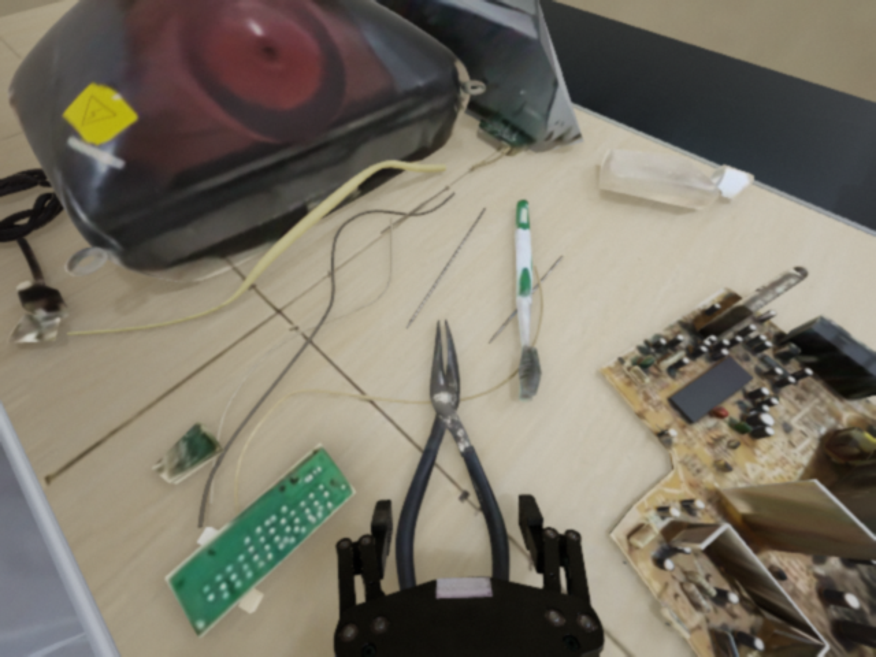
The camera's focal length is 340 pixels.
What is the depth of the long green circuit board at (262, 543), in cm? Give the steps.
True size: about 3.5 cm
Opposite edges: (236, 515), (280, 562)
Apparent size = sqrt((280 - 236)^2 + (562 - 515)^2) = 64 px
Depth = focal length * true size / apparent size = 340 * 3.5 / 64 = 18.6 cm
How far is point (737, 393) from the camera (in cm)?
22.9
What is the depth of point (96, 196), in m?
0.213
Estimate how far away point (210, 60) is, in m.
0.220
